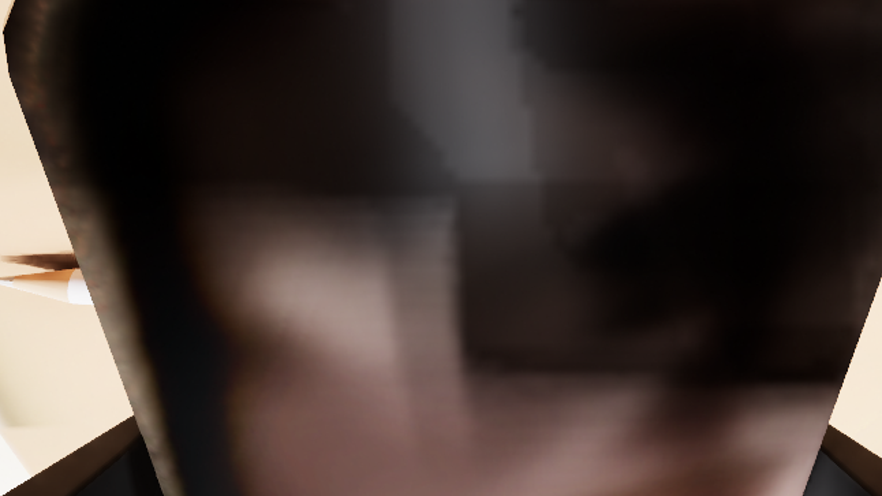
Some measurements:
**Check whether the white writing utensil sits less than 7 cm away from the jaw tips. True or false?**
false

